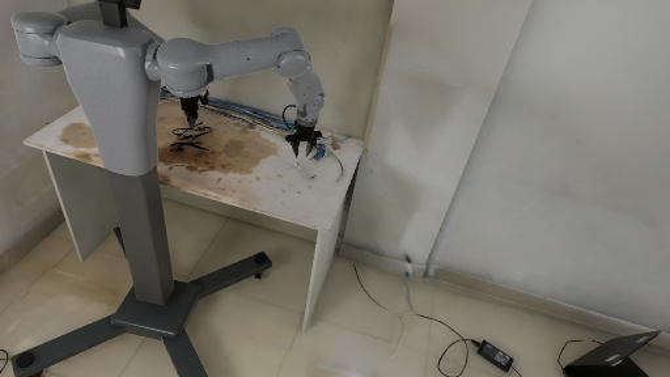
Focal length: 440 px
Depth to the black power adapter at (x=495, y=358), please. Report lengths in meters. That's 2.00 metres.
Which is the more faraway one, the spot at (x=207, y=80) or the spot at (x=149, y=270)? The spot at (x=149, y=270) is further away.
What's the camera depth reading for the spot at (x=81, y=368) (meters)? Maybe 1.74 metres.
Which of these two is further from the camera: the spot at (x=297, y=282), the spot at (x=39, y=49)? I think the spot at (x=297, y=282).
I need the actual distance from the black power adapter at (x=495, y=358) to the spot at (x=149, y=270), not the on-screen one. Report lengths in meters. About 1.54 metres apart.
